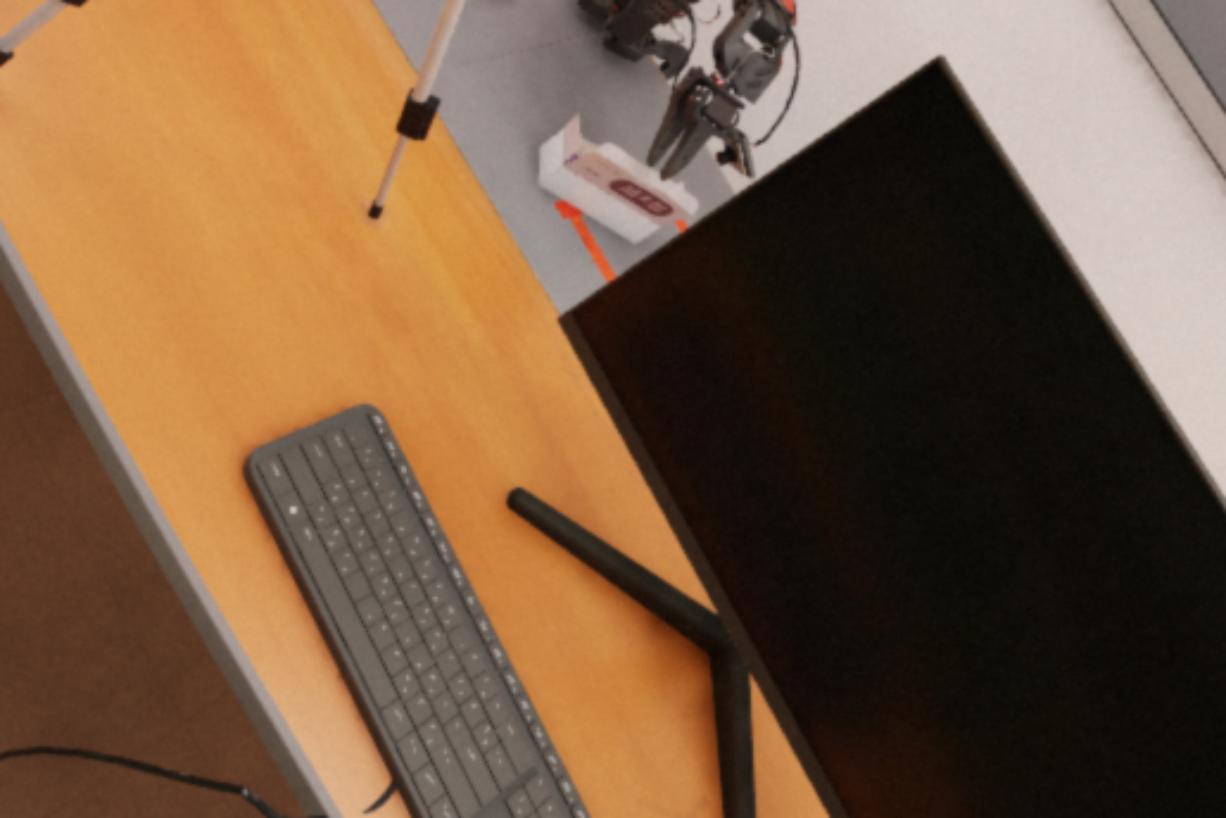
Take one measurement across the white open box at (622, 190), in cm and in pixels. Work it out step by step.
Real span ≈ 15.1 cm
Endpoints: (546, 142), (674, 223)
Apparent span = sqrt((674 - 546)^2 + (223 - 142)^2) = 151 px
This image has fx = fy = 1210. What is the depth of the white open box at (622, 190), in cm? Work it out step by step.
Distance = focal length * real span / apparent span = 1210 * 15.1 / 151 = 121.0 cm
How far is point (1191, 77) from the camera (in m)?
1.249
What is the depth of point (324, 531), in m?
0.835
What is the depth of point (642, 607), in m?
1.026
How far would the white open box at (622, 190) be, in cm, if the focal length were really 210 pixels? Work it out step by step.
Distance = focal length * real span / apparent span = 210 * 15.1 / 151 = 21.0 cm
